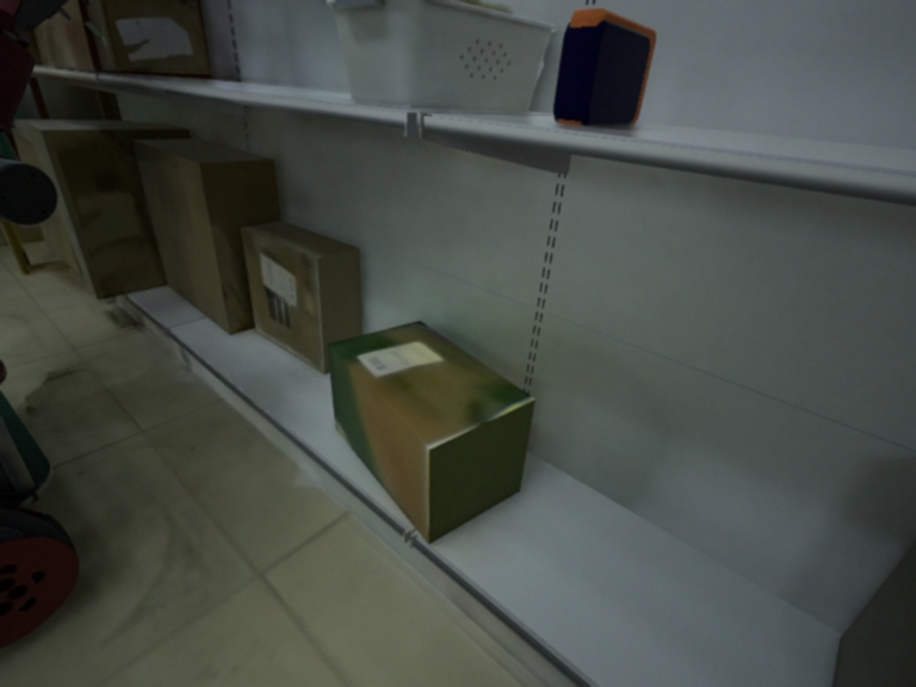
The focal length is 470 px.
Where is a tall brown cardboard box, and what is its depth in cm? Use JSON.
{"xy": [177, 190], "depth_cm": 113.5}
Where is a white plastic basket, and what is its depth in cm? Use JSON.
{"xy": [506, 55], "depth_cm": 54.6}
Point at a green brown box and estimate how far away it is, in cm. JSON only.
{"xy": [412, 385], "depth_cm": 71.6}
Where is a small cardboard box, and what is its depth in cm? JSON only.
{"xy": [294, 313], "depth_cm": 106.3}
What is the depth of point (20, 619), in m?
0.628
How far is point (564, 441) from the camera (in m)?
0.816
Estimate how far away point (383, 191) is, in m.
0.917
